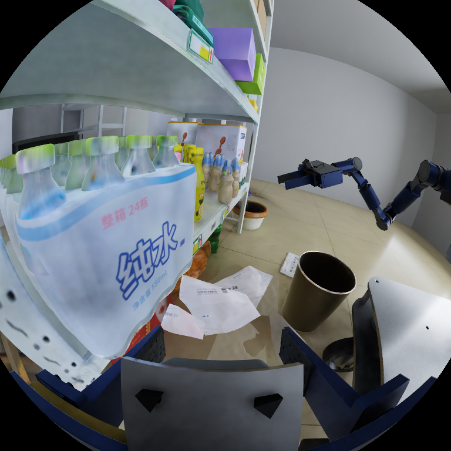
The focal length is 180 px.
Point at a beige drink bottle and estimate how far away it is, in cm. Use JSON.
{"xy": [227, 169], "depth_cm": 62.2}
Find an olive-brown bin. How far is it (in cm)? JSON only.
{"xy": [318, 274], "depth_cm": 69.6}
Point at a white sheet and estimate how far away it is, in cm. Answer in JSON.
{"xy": [254, 283], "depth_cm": 79.8}
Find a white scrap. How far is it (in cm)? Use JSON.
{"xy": [175, 322], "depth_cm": 54.6}
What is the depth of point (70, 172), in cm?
12.7
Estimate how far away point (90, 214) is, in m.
0.102
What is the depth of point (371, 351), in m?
0.237
